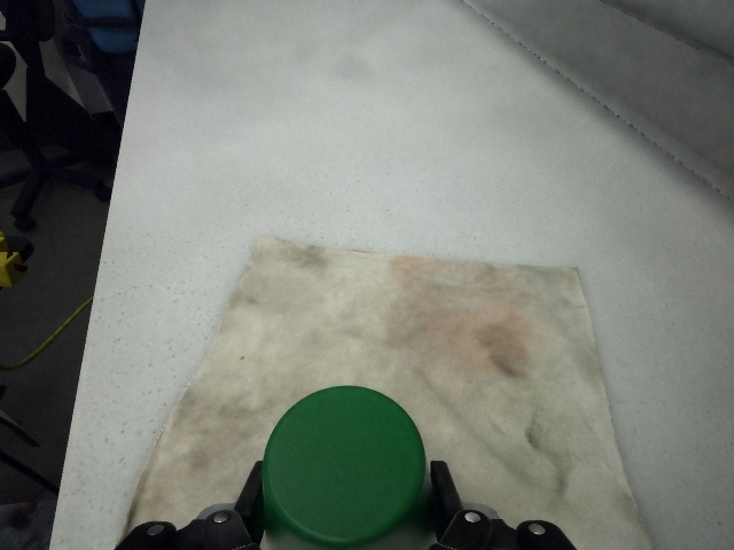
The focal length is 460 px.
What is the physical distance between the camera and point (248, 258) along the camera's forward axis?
0.411 meters

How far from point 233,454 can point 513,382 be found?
0.190 meters

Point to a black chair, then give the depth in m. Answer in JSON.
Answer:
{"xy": [22, 210], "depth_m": 1.706}

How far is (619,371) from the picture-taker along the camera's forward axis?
33.0cm

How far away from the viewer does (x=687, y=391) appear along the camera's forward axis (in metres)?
0.319

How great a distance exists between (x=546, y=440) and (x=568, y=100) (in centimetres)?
49.8

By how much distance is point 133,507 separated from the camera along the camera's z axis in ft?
0.848

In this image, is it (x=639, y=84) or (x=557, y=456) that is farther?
(x=639, y=84)

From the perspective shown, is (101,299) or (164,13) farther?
(164,13)

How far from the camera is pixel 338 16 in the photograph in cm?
85.4

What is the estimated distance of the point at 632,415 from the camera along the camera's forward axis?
1.006 ft

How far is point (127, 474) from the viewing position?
28.1 cm

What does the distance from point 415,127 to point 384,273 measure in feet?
0.859

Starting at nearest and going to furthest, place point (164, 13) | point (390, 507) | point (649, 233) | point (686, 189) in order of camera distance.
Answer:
point (390, 507)
point (649, 233)
point (686, 189)
point (164, 13)

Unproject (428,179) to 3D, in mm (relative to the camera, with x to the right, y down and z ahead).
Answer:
(66, -102, 494)

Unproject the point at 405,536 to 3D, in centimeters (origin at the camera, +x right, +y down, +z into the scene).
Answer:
(1.2, 8.2, 14.5)

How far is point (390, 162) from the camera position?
0.517m

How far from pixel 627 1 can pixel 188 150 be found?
56.8cm
